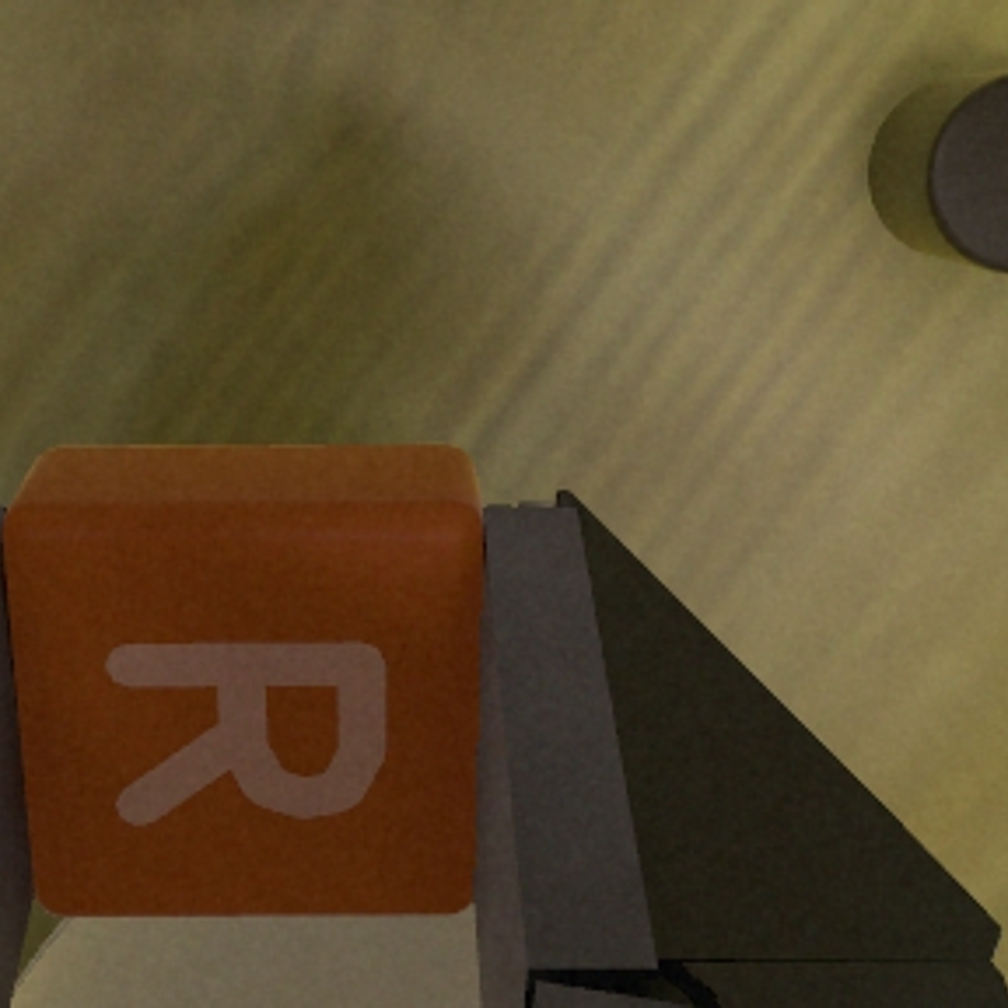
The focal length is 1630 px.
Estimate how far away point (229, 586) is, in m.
0.103
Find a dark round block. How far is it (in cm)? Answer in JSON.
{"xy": [981, 152], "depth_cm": 22.1}
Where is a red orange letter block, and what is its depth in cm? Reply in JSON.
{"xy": [313, 684], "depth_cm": 10.6}
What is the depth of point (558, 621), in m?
0.095
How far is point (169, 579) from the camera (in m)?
0.103
